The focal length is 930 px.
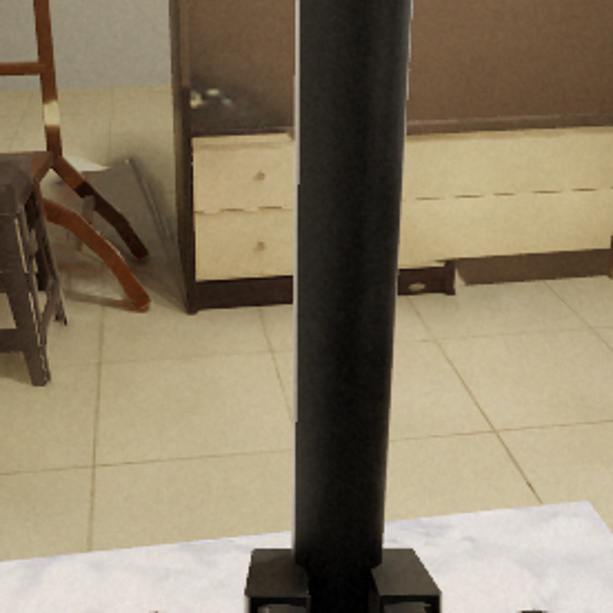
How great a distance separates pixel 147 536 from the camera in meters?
1.615

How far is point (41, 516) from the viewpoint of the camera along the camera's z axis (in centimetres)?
165.7

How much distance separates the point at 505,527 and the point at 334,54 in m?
0.491

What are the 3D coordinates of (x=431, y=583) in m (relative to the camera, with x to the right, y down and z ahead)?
(0.015, 0.034, 0.117)

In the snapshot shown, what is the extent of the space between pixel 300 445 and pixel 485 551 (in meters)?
0.439

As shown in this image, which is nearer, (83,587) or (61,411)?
(83,587)

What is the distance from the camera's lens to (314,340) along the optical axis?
0.108 meters

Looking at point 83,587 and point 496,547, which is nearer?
point 83,587

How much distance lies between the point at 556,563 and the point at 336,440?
44.6 centimetres

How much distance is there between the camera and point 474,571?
1.682ft

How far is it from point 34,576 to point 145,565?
59 mm

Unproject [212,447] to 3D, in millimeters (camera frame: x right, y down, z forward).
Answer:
(-189, 278, 1856)

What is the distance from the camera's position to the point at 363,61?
9.2 cm

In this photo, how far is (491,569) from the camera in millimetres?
514

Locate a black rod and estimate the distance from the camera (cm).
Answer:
(343, 56), 9.2 cm

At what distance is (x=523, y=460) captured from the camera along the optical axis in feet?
6.026

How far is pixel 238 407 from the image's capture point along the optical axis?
6.531 ft
